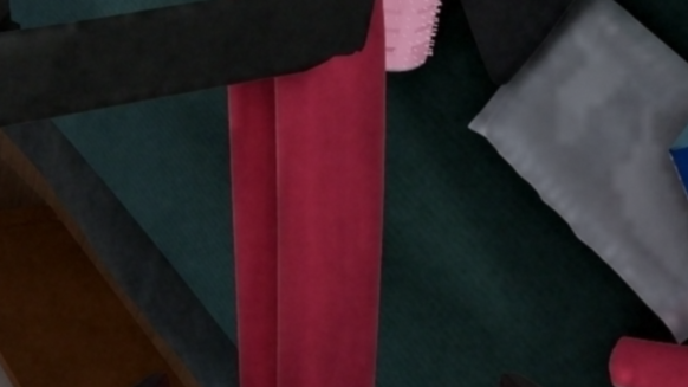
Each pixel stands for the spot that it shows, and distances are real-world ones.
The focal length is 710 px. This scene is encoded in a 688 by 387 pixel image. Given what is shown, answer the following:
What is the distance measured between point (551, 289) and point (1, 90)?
0.601 feet

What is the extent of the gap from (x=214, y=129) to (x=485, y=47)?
14.7 cm

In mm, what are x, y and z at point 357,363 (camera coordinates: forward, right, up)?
(99, 2, -24)

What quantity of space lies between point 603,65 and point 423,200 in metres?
0.080

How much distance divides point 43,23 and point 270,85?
345mm

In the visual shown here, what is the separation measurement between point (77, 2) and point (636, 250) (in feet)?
1.018

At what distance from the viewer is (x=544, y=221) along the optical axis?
0.740 feet

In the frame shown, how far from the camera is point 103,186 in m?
0.398

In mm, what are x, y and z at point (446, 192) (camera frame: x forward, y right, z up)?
(248, 35, 0)

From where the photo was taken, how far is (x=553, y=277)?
0.737ft

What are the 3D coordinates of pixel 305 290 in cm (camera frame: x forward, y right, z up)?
(9.6, -0.5, -1.3)

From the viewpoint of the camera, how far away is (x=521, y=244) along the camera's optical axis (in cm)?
23.1

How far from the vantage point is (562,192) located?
0.670 ft

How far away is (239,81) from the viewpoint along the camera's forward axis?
0.290 ft

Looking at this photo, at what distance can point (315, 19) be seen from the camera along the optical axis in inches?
3.48

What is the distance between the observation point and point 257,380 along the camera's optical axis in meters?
0.116

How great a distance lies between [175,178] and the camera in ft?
1.140
